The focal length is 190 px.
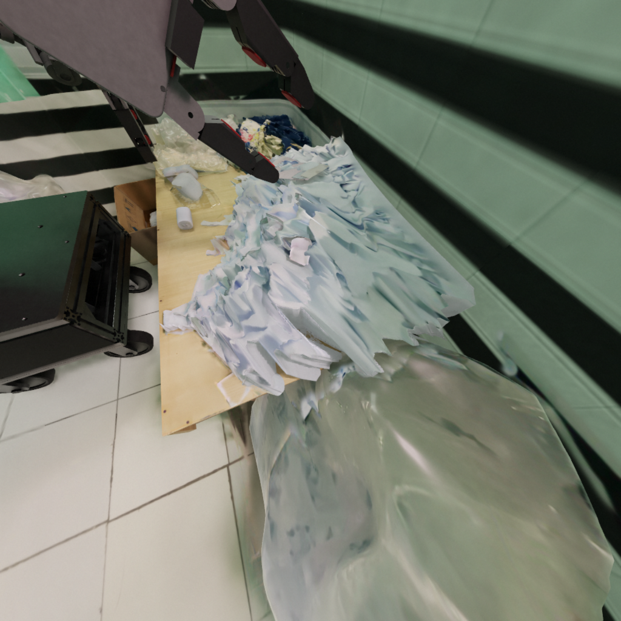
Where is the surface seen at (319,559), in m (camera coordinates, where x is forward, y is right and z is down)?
(0.373, 0.017, 0.492)

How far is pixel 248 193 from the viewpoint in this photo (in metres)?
0.565

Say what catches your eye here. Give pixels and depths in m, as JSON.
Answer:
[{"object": "small white scrap", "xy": [298, 253], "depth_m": 0.395}, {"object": "fabric strip", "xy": [304, 176], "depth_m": 0.529}]

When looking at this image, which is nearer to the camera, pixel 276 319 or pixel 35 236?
pixel 276 319

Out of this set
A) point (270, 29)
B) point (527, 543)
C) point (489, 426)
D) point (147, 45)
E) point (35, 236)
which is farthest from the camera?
point (35, 236)

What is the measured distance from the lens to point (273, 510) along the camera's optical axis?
0.442 meters

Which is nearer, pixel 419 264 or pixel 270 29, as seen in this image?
pixel 270 29

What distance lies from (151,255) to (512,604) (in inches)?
56.51

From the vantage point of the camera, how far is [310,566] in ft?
1.239

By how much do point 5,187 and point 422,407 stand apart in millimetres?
1752

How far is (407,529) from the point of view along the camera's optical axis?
10.61 inches

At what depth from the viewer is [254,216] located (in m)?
0.488

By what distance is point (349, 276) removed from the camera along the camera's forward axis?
0.391 m

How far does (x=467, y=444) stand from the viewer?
0.330 m

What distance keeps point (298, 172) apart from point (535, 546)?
2.823 feet

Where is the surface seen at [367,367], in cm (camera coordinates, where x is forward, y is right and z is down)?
(36.4, 11.1, 10.9)

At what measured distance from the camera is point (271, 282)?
342 mm

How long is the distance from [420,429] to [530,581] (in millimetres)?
197
